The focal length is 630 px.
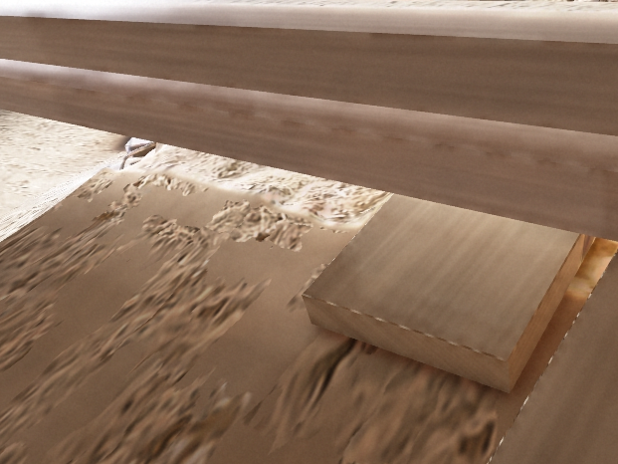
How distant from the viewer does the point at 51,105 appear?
69.4 cm

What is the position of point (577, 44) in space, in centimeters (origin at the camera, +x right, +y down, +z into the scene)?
(13.6, -9.5, 32.0)

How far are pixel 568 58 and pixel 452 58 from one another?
0.216 ft

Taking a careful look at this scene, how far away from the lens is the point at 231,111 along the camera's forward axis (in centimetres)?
51.8

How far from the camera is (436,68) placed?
37.6 cm

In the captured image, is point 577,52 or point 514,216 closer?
point 577,52

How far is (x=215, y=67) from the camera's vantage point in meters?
0.495

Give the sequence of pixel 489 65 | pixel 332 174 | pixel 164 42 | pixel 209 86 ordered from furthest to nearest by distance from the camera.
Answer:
pixel 209 86
pixel 164 42
pixel 332 174
pixel 489 65

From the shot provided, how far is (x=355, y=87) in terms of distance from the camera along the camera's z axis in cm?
42.1

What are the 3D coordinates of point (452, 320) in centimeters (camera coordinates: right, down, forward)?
(9.2, 5.7, 40.7)

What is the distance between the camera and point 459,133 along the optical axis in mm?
415

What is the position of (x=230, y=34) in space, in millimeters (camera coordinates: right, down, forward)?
(-58, -146, 466)

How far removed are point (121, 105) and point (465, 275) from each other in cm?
36.9

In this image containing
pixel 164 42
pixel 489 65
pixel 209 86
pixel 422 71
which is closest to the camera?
pixel 489 65

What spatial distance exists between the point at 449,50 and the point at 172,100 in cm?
28.4

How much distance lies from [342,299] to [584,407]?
0.607ft

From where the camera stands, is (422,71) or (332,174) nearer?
(422,71)

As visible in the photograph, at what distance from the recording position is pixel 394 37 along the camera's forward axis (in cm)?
38.2

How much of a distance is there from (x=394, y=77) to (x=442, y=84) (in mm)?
33

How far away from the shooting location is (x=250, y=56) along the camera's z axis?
0.465 metres

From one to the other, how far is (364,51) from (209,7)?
0.596 feet

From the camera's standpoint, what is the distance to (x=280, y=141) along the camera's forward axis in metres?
0.499

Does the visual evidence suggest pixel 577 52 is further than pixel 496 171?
No
